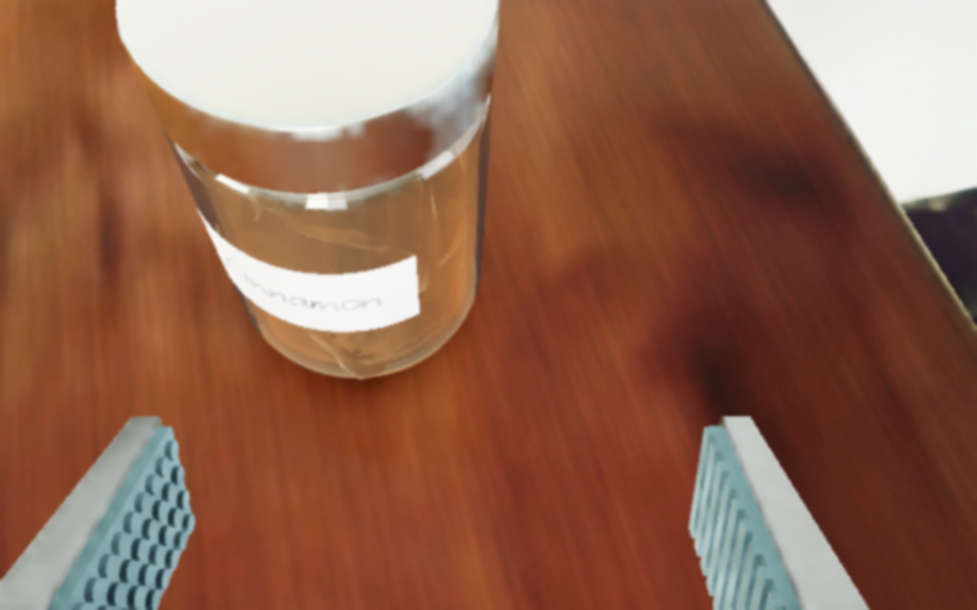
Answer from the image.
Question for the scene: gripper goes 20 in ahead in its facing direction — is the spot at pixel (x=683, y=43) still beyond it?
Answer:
Nope.
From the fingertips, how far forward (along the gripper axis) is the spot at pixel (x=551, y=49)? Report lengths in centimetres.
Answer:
20.4 cm.
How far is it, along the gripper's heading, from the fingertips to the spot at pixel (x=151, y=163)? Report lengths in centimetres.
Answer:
14.9 cm.
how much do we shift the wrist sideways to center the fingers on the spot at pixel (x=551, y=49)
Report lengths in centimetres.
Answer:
3.3 cm to the right.
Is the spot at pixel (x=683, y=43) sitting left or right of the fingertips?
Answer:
Right.
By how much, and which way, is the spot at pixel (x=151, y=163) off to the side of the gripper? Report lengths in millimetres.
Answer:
109 mm to the left.
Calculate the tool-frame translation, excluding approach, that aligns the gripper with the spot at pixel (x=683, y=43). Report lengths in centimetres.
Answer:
8.5 cm to the right; 3.2 cm up.
